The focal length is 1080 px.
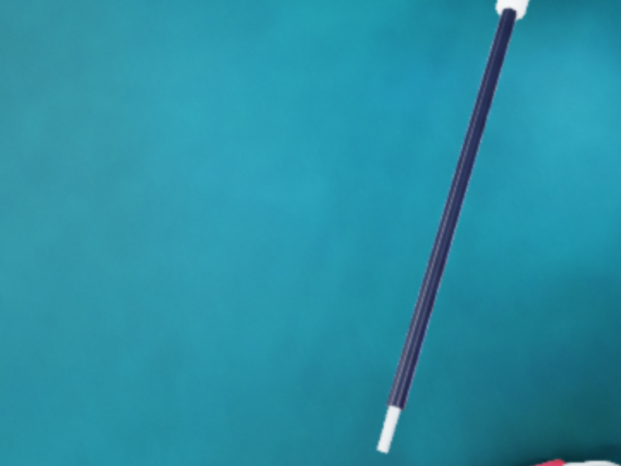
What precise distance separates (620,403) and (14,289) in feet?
0.575

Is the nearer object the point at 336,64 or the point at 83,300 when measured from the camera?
the point at 83,300

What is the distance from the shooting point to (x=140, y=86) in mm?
343

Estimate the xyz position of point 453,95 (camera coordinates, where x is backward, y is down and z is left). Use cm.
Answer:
(-32.7, -4.2, -4.4)

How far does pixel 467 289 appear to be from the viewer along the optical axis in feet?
0.988

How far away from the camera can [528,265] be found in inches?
11.88

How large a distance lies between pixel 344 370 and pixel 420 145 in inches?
2.88

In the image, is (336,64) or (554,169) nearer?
(554,169)

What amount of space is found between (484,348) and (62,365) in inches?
4.67

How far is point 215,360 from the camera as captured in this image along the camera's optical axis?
30.3cm

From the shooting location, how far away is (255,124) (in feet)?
1.089

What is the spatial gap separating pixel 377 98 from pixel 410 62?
1.6 cm

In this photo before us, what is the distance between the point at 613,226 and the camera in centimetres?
30.3

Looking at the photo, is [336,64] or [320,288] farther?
[336,64]

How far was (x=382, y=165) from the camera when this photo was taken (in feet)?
1.052

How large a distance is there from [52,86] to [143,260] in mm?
69

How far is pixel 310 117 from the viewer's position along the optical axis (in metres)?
0.330

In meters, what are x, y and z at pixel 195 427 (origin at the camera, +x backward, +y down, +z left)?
(-0.296, 0.053, 0.031)

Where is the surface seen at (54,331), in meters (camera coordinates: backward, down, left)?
(-0.313, 0.028, 0.073)

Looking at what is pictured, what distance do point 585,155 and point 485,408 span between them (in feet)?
0.271

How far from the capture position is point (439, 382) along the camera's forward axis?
0.291 meters
